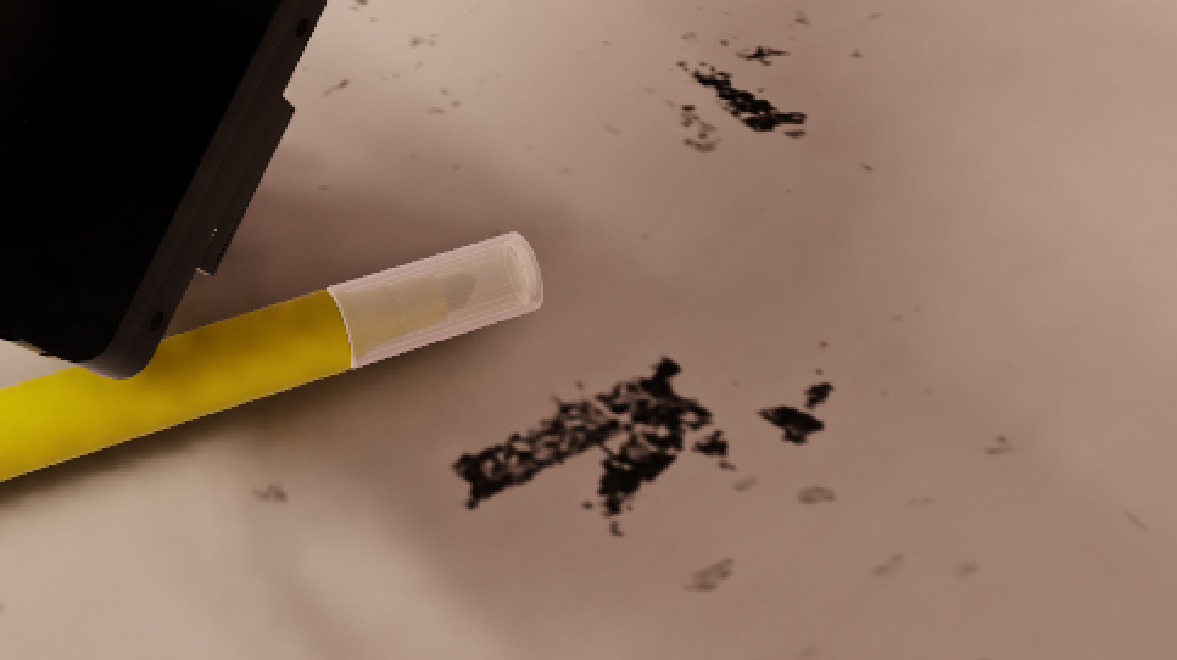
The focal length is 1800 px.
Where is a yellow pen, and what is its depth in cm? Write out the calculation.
Position in the image: (28, 420)
Edge pixels: (48, 375), (75, 457)
Apparent span = sqrt((75 - 48)^2 + (457 - 375)^2) = 86 px
Physical span ≈ 1.5 cm
Distance from the camera = focal length * physical span / apparent span = 1800 * 1.5 / 86 = 31.4 cm
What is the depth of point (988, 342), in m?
0.325
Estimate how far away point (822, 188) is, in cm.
35.2
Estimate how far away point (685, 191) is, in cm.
35.2
